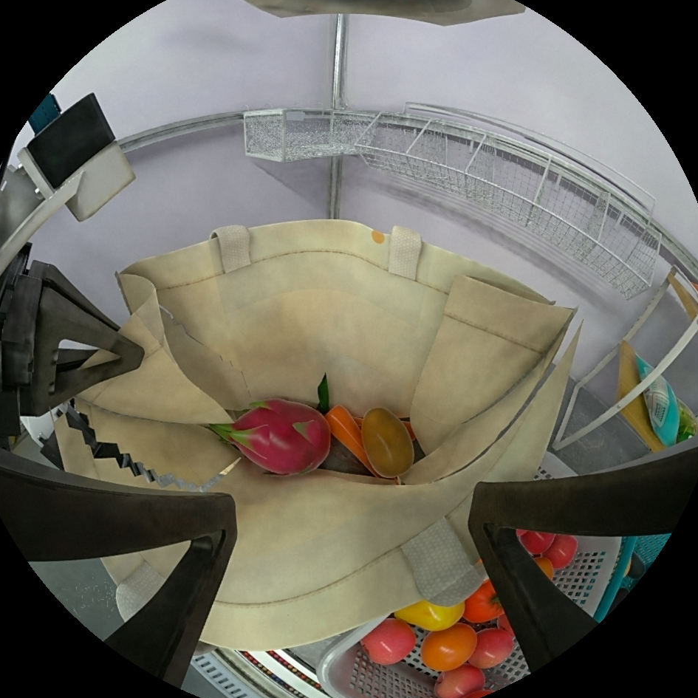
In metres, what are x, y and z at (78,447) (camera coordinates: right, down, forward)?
(-0.147, 0.056, 0.082)

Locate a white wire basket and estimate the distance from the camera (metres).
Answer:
(535,204), 0.263 metres

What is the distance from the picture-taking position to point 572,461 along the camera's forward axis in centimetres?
33.5

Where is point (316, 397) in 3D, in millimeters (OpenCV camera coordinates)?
(-43, 65, 348)

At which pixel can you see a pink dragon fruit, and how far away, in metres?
(303,436), 0.275 metres

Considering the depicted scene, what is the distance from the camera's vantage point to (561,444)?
1.087 feet

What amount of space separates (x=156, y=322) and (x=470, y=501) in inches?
7.95

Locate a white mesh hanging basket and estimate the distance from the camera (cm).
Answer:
[287,112], 40.7 cm

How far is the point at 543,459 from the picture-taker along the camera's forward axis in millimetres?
242

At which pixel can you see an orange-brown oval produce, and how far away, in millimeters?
(390, 452), 280 millimeters

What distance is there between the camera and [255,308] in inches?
9.06

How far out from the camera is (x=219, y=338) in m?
0.227

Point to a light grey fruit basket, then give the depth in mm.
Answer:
(359,633), 128 mm

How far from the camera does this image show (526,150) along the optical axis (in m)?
0.304

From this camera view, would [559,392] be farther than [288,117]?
No

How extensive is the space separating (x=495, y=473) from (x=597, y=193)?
1.655ft

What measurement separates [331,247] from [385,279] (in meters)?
0.057

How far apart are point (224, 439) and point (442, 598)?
307mm

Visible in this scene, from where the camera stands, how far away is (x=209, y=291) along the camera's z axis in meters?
0.189

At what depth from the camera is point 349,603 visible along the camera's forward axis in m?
0.078

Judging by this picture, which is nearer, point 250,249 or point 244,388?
point 250,249

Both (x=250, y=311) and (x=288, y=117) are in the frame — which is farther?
(x=288, y=117)

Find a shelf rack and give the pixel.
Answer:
(628, 373)
